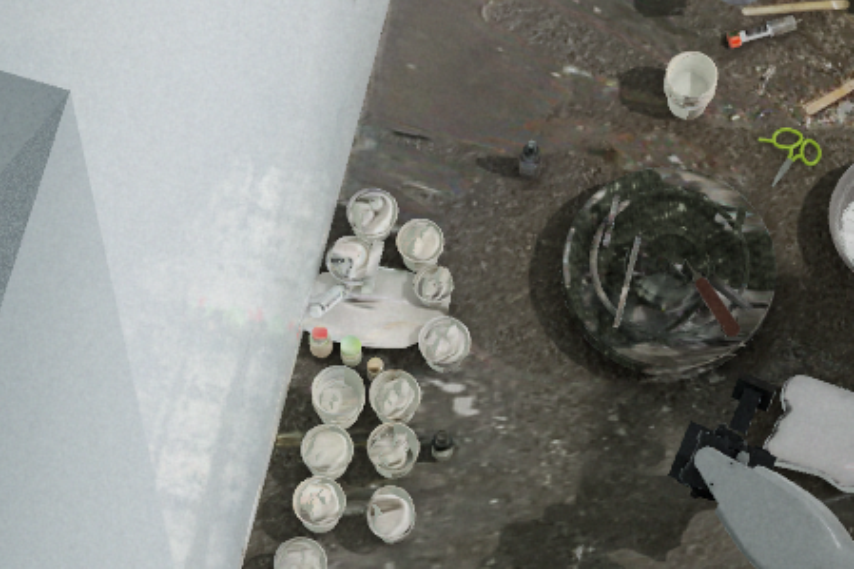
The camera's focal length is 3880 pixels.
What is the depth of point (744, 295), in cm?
445.4
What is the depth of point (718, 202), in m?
4.50
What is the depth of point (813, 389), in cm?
442.7
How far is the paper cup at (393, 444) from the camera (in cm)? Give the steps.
Actual span ~ 6.3 cm
Edges: (393, 422), (393, 477)
Apparent span = 477 - 422 = 55 px
Distance = focal length * actual span / apparent span = 3880 * 6.3 / 55 = 444.4 cm
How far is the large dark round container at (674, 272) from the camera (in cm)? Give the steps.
Actual span ~ 24.6 cm
Edges: (561, 272), (776, 272)
Apparent span = 776 - 561 = 215 px
Distance = focal length * actual span / apparent span = 3880 * 24.6 / 215 = 443.9 cm
